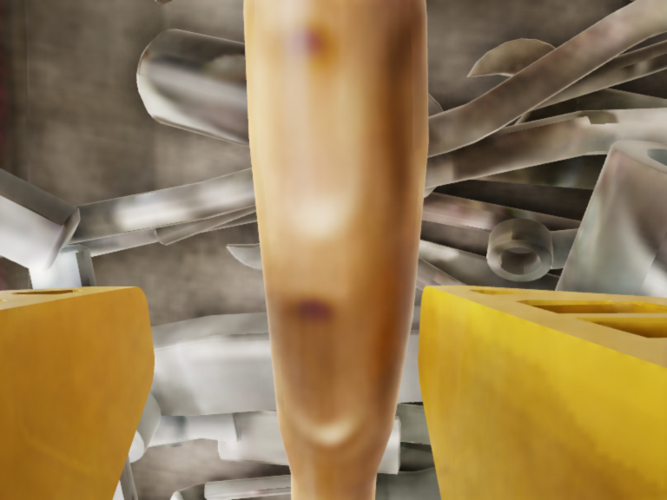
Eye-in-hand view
The point at (122, 431) lies at roughly 0.07 m from the camera.
Of the point at (507, 207) and the brown handled screwdriver at pixel (335, 291), the camera is closer to the brown handled screwdriver at pixel (335, 291).
Out of the point at (478, 95) and the point at (620, 31), the one further from the camera is the point at (478, 95).
Seen from the camera, the point at (231, 288) lies at a depth of 0.13 m.
The point at (595, 167) lies at roughly 0.11 m from the camera.
In camera coordinates, the point at (515, 154) has a depth of 0.10 m.
The brown handled screwdriver at pixel (335, 291) and the point at (231, 288) are 0.07 m apart.
